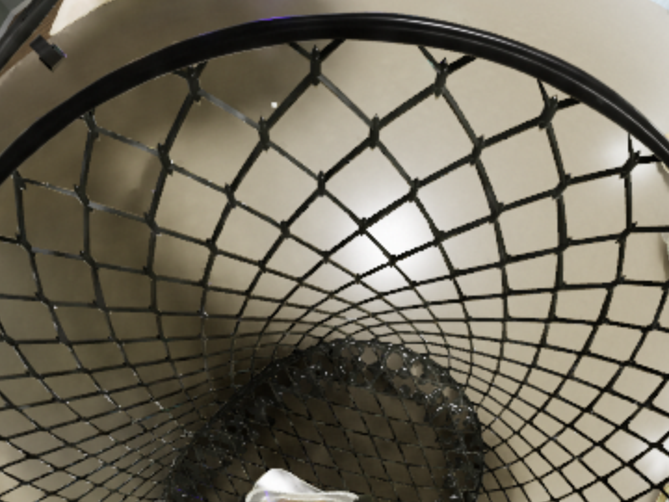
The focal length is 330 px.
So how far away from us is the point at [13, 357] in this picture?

11.5 cm

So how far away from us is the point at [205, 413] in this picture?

11.4 cm

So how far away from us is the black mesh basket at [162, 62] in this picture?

2.6 cm

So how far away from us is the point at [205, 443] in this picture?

11.1 cm

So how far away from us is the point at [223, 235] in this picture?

13.4 cm

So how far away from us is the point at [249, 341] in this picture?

12.3 cm

